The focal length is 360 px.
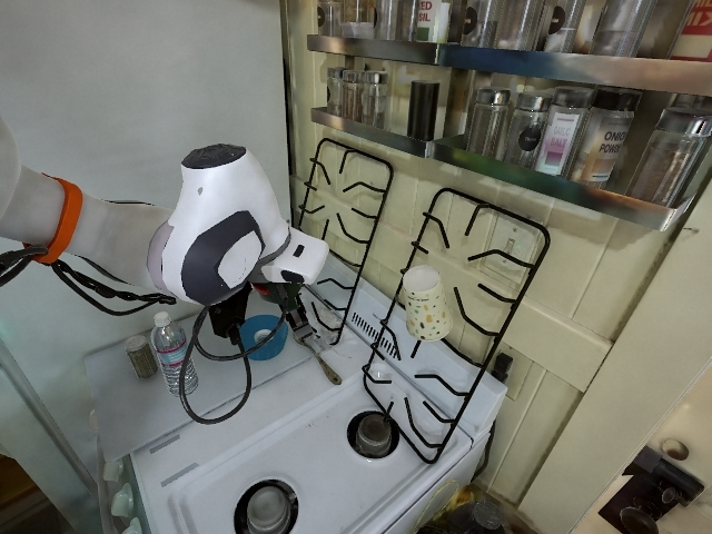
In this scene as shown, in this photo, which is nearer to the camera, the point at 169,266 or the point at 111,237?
the point at 169,266

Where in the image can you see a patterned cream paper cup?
(425, 300)

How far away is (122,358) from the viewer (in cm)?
79.8

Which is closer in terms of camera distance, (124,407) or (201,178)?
(201,178)

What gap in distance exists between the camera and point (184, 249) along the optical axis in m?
0.348

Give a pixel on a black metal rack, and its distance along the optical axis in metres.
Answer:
(497, 296), 0.530 metres

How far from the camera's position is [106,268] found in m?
0.395

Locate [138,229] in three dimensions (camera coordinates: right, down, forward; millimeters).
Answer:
(-223, -38, 373)

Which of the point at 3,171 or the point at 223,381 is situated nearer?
the point at 3,171

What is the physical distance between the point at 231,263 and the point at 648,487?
2.722 ft

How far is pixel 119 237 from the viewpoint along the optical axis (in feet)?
1.241

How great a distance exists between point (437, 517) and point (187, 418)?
550 mm

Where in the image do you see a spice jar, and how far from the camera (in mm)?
[612, 131], 402 mm

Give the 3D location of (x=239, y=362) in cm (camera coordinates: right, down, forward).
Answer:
(-25.7, 21.1, 80.6)

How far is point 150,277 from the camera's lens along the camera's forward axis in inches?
14.63

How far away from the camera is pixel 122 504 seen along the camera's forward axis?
2.026 feet

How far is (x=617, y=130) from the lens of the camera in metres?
0.401

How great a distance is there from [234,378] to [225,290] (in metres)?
0.458

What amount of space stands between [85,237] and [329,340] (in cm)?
61.1

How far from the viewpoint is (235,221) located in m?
0.380
